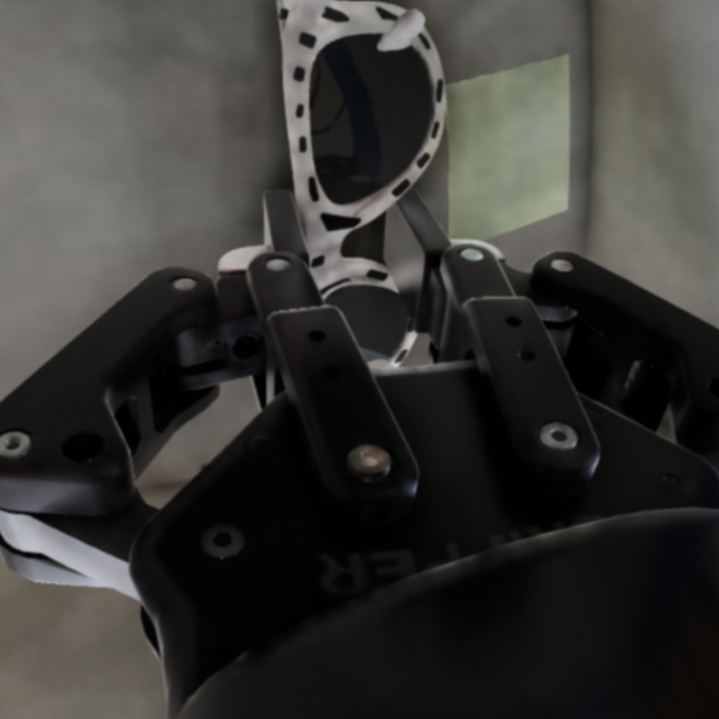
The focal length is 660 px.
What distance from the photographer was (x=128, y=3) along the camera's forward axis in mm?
129

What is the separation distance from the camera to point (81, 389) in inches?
3.61

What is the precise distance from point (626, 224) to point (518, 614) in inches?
6.47

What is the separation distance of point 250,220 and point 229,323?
2.31 inches

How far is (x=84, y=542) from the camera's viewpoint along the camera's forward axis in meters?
0.08

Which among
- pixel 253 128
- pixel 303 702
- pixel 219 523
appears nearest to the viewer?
pixel 303 702

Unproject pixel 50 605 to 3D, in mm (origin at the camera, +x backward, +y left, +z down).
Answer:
(-187, 91, 83)

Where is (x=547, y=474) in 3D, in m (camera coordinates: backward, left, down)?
(-0.082, -0.024, 0.015)

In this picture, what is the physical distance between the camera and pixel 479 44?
0.16 metres

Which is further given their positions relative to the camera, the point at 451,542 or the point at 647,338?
the point at 647,338

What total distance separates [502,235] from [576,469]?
0.13 meters

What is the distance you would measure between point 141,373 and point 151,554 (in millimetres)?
38

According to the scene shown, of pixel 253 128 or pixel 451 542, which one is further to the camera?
pixel 253 128

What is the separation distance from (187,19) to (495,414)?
112 millimetres

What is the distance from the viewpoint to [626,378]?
12.4 cm

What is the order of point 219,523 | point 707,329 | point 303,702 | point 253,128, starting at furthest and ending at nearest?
point 253,128
point 707,329
point 219,523
point 303,702

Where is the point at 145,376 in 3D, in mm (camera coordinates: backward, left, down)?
(-106, 35, 4)

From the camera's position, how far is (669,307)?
0.12m

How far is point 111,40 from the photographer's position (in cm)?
13.3

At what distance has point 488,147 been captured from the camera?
178 millimetres

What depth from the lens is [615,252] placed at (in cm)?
19.4

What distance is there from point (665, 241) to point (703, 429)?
0.09 metres
